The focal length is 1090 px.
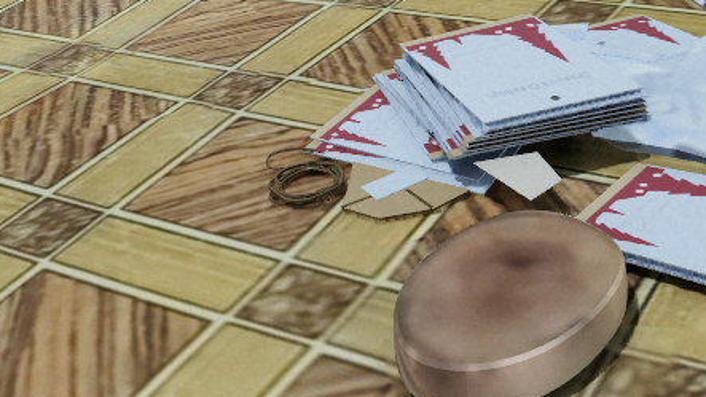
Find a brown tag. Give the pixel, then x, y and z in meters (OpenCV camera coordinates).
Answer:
(375, 200), at (0.009, 0.001, 0.429)

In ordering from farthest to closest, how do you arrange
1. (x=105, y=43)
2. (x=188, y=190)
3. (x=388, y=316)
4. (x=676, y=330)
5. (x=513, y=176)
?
(x=105, y=43)
(x=188, y=190)
(x=513, y=176)
(x=388, y=316)
(x=676, y=330)

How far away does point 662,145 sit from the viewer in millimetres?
407

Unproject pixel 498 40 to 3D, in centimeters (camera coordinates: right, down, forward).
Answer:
(6.4, -7.0, 47.9)

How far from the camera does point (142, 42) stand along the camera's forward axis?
0.617 metres

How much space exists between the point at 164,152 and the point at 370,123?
9.4 centimetres

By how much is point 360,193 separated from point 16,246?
0.459ft

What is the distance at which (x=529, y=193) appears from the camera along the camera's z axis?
0.395 metres

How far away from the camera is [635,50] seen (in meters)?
0.499

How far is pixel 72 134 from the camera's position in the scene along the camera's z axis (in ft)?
1.724

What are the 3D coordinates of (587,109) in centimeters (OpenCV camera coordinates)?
(9.1, -3.4, 41.8)

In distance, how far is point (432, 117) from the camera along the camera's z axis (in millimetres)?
455

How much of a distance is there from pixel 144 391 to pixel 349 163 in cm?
14.9

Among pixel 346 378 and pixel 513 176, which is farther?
pixel 513 176

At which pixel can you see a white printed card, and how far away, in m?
[365, 123], 0.484 m

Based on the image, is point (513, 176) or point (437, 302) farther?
point (513, 176)

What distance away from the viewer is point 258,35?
23.64 inches

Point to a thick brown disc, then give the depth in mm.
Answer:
[521, 321], 326 mm

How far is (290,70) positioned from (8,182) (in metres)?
0.148

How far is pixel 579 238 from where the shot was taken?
0.360 meters
